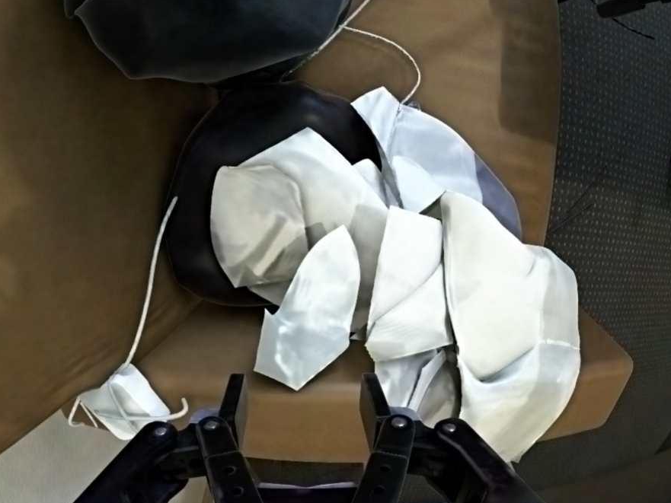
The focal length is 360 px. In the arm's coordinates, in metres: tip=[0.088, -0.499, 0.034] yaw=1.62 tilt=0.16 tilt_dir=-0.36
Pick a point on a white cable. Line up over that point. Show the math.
White cable: pixel (126, 363)
Going straight down, the gripper lands at: (313, 281)
Gap right in the image ≈ -0.160 m
Gap up in the image ≈ -0.066 m
Image right, in the arm's axes = (cos(yaw), sin(yaw)) = (cos(1.62), sin(1.62)) = (-0.049, 0.999)
Image up, in the arm's axes = (-sin(yaw), cos(yaw)) = (-0.999, -0.049)
Move = gap right × image right + gap up × image up = -0.160 × (-0.049, 0.999) + (-0.066) × (-0.999, -0.049) = (0.074, -0.157) m
New position = tip + move = (0.088, -0.499) + (0.074, -0.157) = (0.162, -0.656) m
Length of the move = √(0.074² + (-0.157)²) = 0.174 m
Already lined up (within 0.02 m)? 0.174 ≥ 0.02, so no
